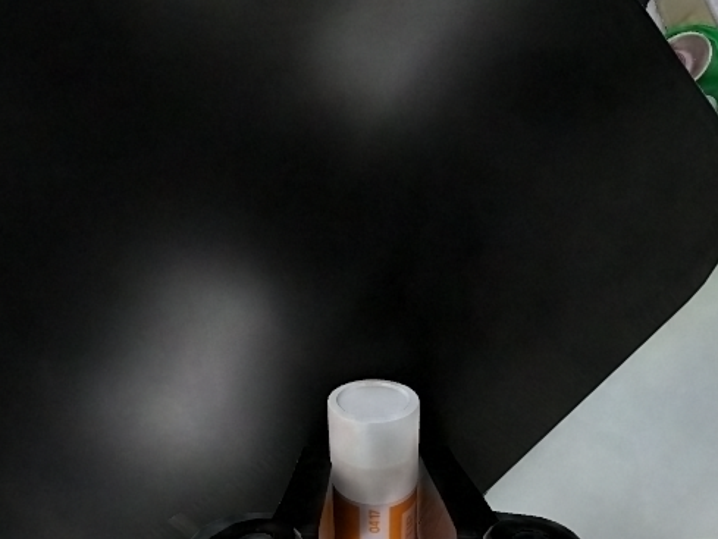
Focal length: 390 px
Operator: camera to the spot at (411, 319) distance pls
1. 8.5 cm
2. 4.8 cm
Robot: 1
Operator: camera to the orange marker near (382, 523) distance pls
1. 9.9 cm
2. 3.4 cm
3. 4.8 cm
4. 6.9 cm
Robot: 4
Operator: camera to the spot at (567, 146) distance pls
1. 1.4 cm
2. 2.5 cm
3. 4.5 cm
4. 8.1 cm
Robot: 4
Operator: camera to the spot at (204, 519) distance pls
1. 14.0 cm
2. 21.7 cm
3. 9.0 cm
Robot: 3
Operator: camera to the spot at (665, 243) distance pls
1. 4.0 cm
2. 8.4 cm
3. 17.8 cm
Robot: 2
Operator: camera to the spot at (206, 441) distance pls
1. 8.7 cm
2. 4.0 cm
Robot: 1
